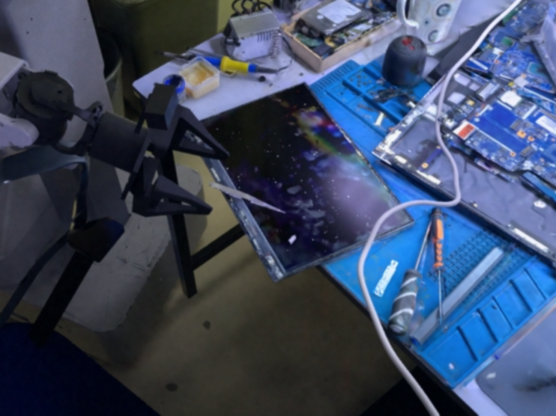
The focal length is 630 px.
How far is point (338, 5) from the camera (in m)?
1.095
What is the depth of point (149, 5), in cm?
172.7
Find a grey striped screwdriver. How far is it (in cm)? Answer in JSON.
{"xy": [400, 303], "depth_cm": 77.1}
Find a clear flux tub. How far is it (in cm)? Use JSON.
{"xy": [204, 72], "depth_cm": 106.5}
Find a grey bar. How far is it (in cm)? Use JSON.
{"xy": [451, 297], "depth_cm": 78.3}
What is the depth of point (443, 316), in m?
0.771
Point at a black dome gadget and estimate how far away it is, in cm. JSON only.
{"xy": [405, 73], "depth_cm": 98.9}
